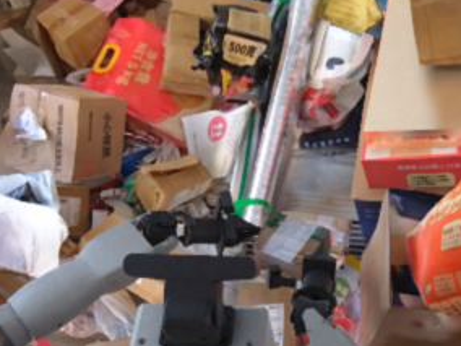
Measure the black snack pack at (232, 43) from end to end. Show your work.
Physical size ≈ 22.7 cm
Opposite edges: (232, 4), (232, 97)
Apparent size = 97 - 4 = 93 px
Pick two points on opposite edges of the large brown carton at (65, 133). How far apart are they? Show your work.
Physical size ≈ 27.9 cm
Opposite edges: (8, 126), (123, 140)
Apparent size = sqrt((123 - 8)^2 + (140 - 126)^2) = 116 px
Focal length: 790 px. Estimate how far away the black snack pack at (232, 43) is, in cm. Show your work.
Distance = focal length * physical size / apparent size = 790 * 22.7 / 93 = 192.8 cm
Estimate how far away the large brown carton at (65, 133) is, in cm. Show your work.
Distance = focal length * physical size / apparent size = 790 * 27.9 / 116 = 190.0 cm
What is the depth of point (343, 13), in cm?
206.2
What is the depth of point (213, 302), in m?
1.022
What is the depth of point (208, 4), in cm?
207.6
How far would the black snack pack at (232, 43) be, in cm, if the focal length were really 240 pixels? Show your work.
Distance = focal length * physical size / apparent size = 240 * 22.7 / 93 = 58.6 cm
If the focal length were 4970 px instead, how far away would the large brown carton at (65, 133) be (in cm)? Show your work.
Distance = focal length * physical size / apparent size = 4970 * 27.9 / 116 = 1195.4 cm
